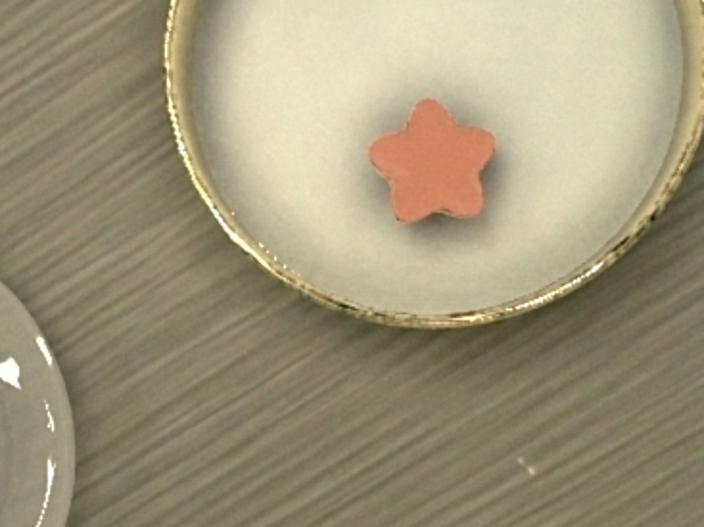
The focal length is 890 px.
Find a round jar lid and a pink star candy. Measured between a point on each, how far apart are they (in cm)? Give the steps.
Round jar lid: pixel (367, 2), depth ≈ 15.0 cm
Pink star candy: pixel (434, 140), depth ≈ 14.2 cm
Offset across the image ≈ 2.7 cm
Depth offset = 15.0 - 14.2 = 0.8 cm
Straight-line distance = √(offset across the image² + depth offset²) = √(2.7² + 0.8²) = 2.8 cm
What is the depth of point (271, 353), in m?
0.153
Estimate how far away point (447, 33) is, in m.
0.149
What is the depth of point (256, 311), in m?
0.154
